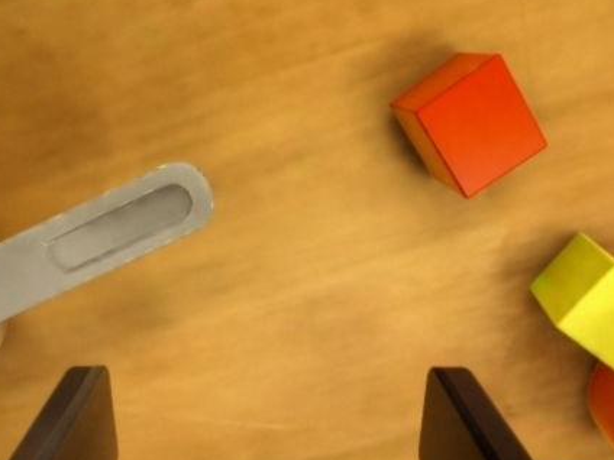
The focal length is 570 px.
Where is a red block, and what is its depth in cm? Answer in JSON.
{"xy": [471, 138], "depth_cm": 17.0}
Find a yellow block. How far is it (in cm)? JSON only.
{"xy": [593, 318], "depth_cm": 20.0}
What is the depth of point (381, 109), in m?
0.198
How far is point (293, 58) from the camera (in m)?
0.190
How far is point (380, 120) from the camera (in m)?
0.199
